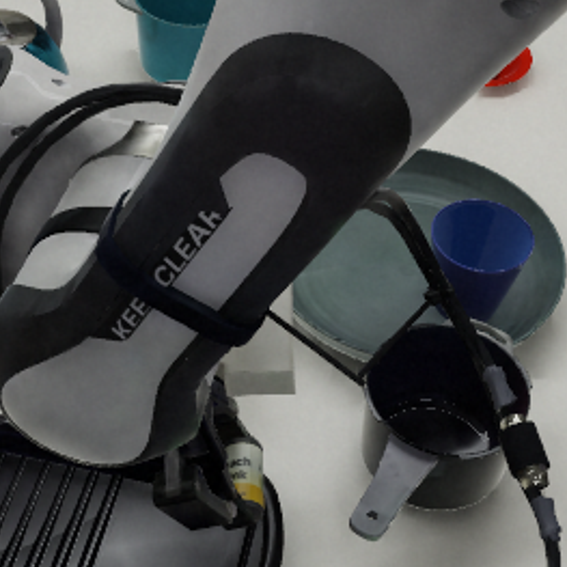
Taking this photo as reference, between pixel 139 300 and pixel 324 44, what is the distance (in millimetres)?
122

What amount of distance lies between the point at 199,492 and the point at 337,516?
192 millimetres

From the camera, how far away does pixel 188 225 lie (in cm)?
37.8

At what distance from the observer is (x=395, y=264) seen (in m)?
1.004

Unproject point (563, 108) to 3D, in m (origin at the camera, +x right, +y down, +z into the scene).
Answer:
(0.273, -0.171, 1.176)

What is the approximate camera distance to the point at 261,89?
0.339 meters

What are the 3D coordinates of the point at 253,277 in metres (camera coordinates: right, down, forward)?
(-0.010, -0.002, 0.390)

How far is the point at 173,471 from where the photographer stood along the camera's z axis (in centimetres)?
67.5

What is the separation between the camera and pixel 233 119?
34.7 cm

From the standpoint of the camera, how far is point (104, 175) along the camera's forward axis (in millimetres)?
501

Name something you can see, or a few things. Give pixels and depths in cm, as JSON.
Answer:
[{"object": "teal kettle", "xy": [46, 48], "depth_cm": 109.6}]

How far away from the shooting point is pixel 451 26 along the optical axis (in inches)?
13.17

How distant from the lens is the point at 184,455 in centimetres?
68.4
